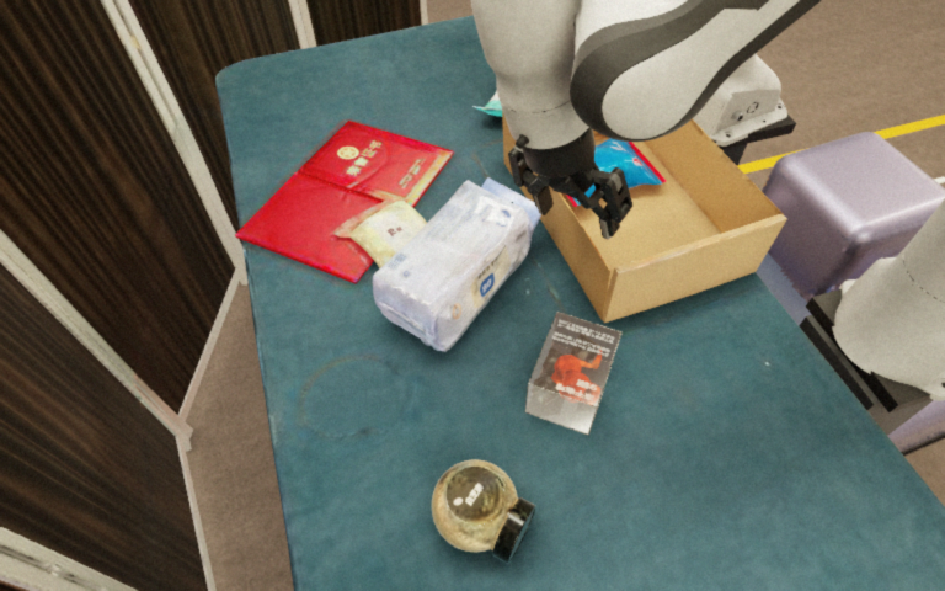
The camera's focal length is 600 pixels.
> i wonder if the clear box at pixel (570, 355) is wider than 5 centimetres
Format: JSON
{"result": true}
> Distance of the red certificate folder from the lens? [cm] Round it. Format: JSON
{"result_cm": 100}
> Can you estimate how wide the round jar at pixel (480, 500) actually is? [cm] Round it. Format: JSON
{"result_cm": 8}
> Roughly how long would you say the clear box at pixel (570, 355) is? [cm] Round it. Format: JSON
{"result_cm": 13}
